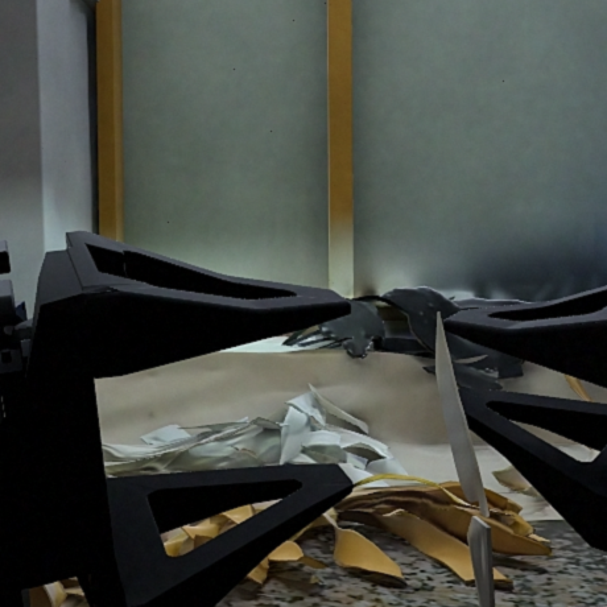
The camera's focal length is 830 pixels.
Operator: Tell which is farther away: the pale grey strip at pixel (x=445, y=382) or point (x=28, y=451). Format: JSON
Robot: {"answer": "pale grey strip at pixel (x=445, y=382)"}
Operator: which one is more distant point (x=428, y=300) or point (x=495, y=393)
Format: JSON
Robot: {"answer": "point (x=428, y=300)"}
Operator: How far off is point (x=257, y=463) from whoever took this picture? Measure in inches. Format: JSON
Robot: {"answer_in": 28.2}
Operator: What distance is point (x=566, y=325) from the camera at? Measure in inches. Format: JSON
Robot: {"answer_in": 9.3}
